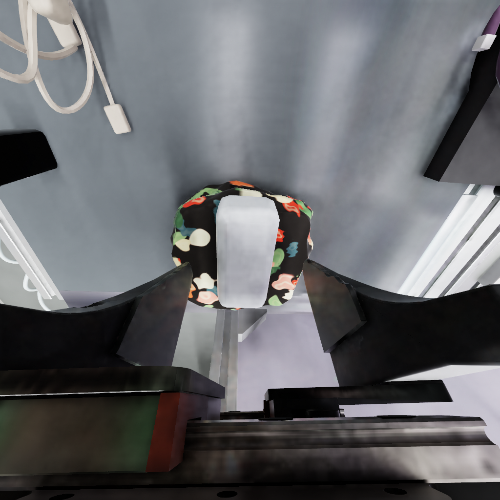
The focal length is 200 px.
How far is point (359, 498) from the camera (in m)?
0.02
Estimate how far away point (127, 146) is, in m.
0.17
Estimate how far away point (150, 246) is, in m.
0.23
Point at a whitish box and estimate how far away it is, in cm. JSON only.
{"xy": [235, 223], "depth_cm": 12.1}
